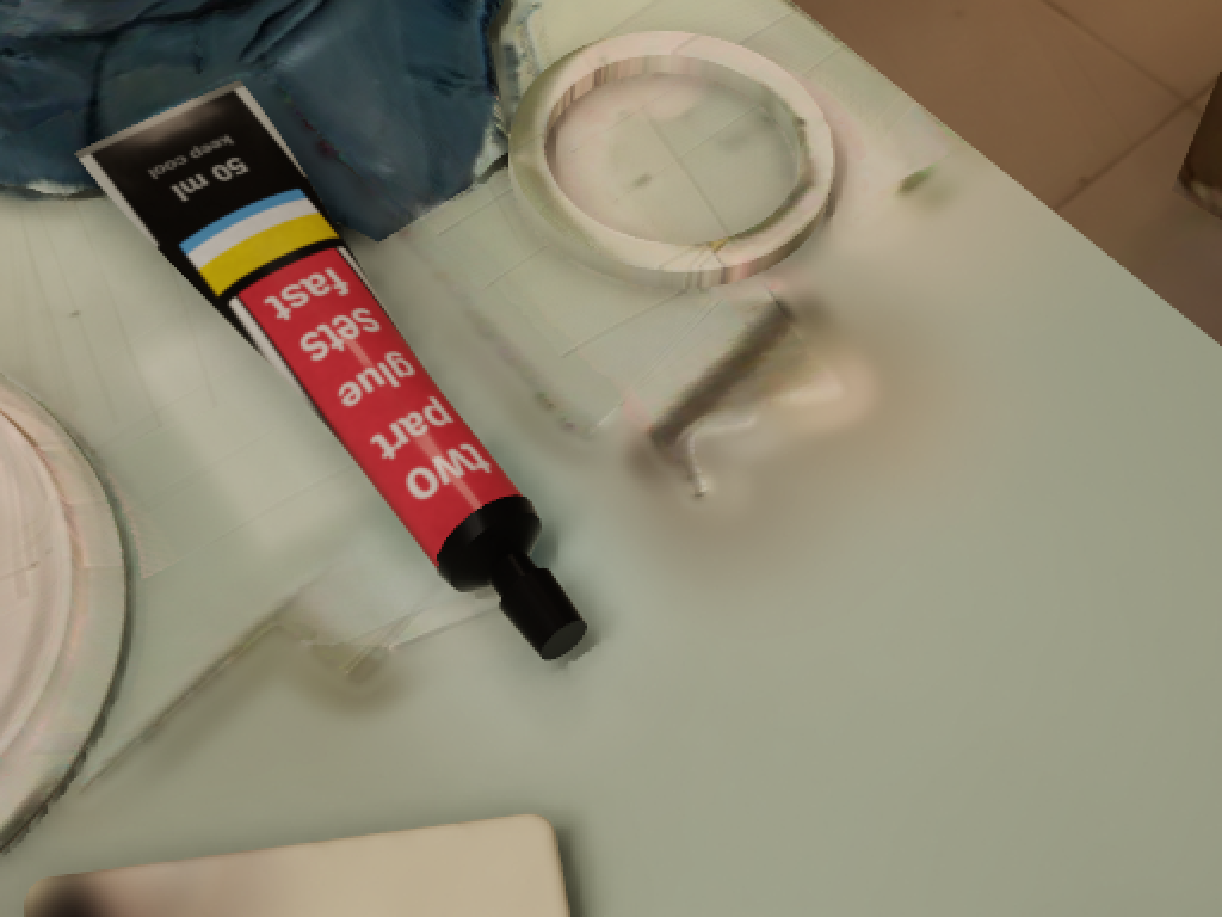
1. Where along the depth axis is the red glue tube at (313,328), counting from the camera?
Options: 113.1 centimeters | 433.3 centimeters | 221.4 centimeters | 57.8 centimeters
57.8 centimeters
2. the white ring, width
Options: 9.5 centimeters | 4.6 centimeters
9.5 centimeters
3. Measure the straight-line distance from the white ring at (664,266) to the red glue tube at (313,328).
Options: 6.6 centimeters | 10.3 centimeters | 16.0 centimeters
10.3 centimeters
